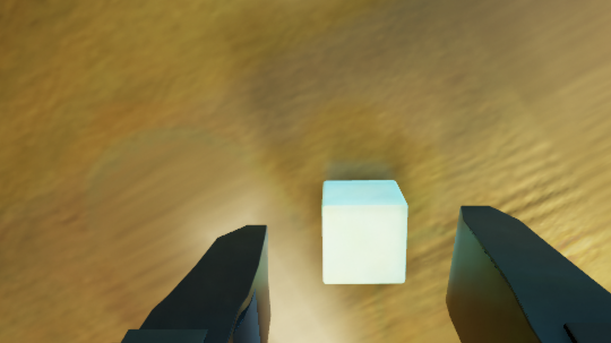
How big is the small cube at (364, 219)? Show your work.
Physical size ~ 3.1 cm
Opposite edges: (364, 181), (364, 284)
Apparent size = 284 - 181 = 103 px
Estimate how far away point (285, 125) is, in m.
0.132
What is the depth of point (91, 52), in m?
0.126
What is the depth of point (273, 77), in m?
0.128
